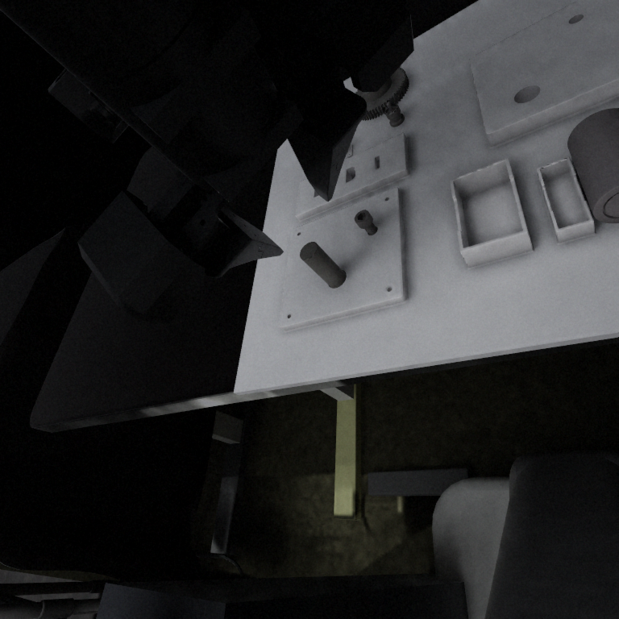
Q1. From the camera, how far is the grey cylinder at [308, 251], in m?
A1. 0.289

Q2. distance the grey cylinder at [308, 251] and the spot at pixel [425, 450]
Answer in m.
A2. 0.866

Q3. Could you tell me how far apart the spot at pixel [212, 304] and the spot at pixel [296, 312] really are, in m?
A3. 0.140

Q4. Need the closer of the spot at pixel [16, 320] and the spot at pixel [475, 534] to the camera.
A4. spot at pixel [475, 534]

